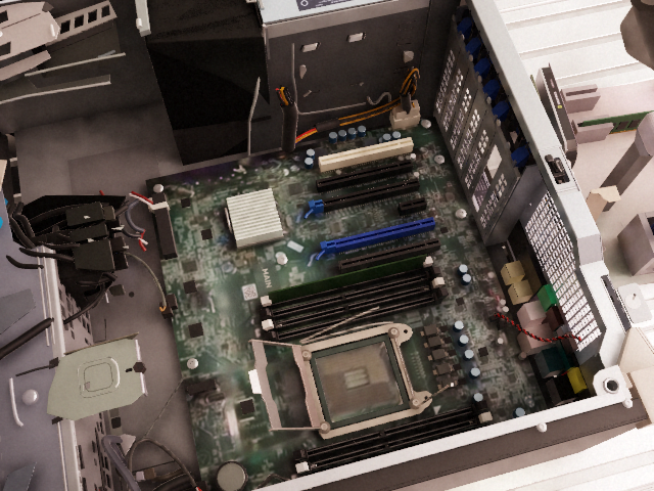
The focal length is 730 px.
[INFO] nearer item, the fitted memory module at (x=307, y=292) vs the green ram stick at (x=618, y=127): The fitted memory module.
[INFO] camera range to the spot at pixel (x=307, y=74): 60.0 centimeters.
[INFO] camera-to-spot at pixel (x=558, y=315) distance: 56.4 centimeters.
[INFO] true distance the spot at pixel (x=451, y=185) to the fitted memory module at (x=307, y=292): 16.9 centimeters.
